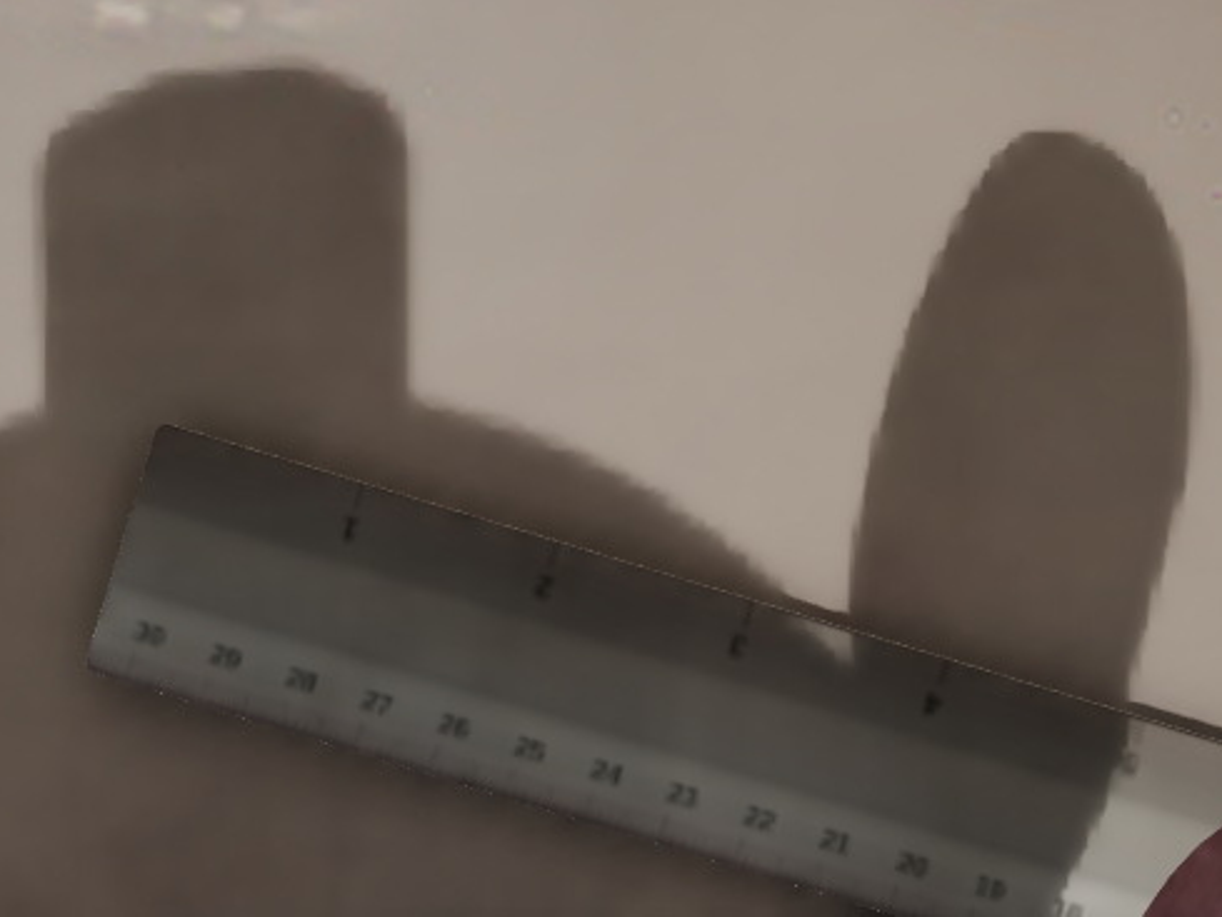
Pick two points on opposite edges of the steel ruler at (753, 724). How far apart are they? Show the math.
Physical size ≈ 3.3 cm
Edge pixels: (712, 861), (788, 609)
Size in the image = sqrt((788 - 712)^2 + (861 - 609)^2) = 263 px
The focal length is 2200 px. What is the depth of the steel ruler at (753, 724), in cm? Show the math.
Distance = focal length * physical size / size in the image = 2200 * 3.3 / 263 = 27.6 cm
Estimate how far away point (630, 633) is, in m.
0.276
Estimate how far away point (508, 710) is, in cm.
27.6
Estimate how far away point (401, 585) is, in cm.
27.6
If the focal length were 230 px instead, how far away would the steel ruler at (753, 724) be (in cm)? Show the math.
Distance = focal length * physical size / size in the image = 230 * 3.3 / 263 = 2.9 cm
